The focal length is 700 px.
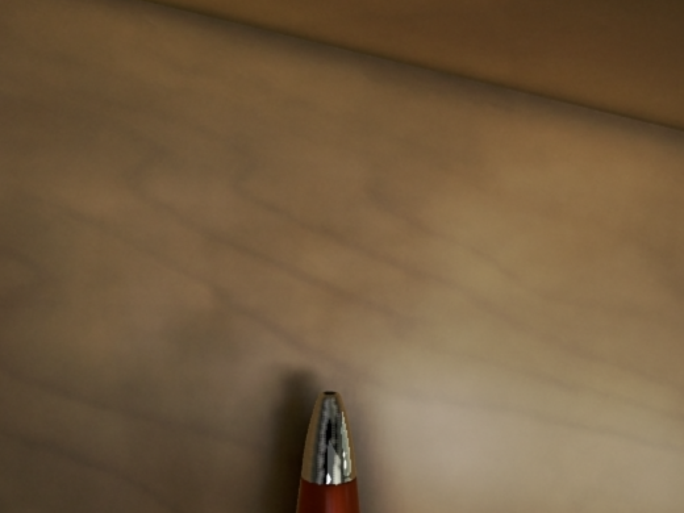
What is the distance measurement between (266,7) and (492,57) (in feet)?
0.132

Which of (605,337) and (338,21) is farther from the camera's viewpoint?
(605,337)

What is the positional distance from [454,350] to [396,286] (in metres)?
0.017

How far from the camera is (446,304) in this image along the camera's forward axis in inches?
5.43

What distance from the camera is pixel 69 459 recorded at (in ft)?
0.426

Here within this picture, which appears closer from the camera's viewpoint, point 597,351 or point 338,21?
point 338,21

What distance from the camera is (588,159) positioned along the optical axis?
14.1cm

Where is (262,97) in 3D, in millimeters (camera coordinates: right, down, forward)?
(-15, -30, 134)

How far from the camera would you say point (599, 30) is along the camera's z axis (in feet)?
0.336

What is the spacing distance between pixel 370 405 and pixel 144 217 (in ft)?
0.186

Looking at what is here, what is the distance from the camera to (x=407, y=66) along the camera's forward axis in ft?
0.448

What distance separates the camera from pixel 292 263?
0.134 m

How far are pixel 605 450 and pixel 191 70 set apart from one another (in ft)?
0.366

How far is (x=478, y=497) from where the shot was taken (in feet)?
0.455

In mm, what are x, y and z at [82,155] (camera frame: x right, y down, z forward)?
(-49, -19, 130)

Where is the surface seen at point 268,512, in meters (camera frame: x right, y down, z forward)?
(-0.014, 0.050, 0.134)

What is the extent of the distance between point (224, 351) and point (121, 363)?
0.063 ft

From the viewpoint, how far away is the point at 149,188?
0.131 meters

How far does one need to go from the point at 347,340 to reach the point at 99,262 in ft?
0.162

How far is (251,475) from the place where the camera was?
0.439ft
